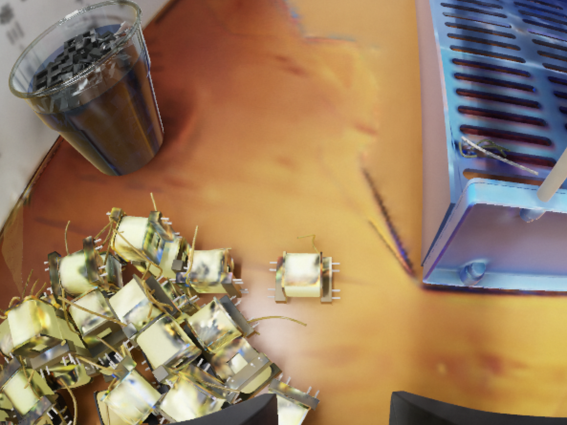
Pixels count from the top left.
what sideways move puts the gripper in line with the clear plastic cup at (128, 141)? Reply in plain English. Something like 3.3 inches left.
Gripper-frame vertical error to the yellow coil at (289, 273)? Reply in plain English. Moving 1.0 inches up aligns it.
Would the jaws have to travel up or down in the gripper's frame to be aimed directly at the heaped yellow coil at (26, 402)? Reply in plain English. You'd move down.
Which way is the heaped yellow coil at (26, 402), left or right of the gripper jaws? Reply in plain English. I'm going with left.
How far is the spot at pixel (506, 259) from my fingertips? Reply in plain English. About 3.2 inches.
